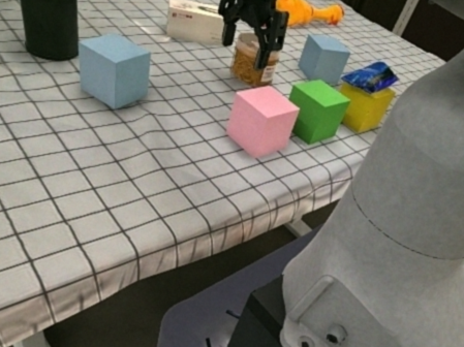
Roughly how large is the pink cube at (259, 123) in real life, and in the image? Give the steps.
Real span ~ 10.8 cm
Opposite edges: (249, 153), (272, 87)
Span in pixels = sqrt((272 - 249)**2 + (153 - 87)**2) = 70 px
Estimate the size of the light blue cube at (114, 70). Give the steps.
Real span ~ 11.6 cm
Opposite edges: (114, 33), (114, 108)
Span in pixels = 108 - 33 = 75 px
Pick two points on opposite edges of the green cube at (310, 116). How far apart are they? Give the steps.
Real span ~ 10.3 cm
Opposite edges: (300, 138), (326, 83)
Span in pixels = sqrt((326 - 300)**2 + (138 - 83)**2) = 61 px
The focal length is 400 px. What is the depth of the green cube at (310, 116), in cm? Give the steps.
Depth = focal length * real span / span in pixels = 400 * 10.3 / 61 = 67.5 cm
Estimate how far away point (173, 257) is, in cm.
45.4
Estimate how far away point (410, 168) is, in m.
0.257
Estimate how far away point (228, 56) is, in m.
0.816
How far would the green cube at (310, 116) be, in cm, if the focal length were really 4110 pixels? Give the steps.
Depth = focal length * real span / span in pixels = 4110 * 10.3 / 61 = 694.0 cm
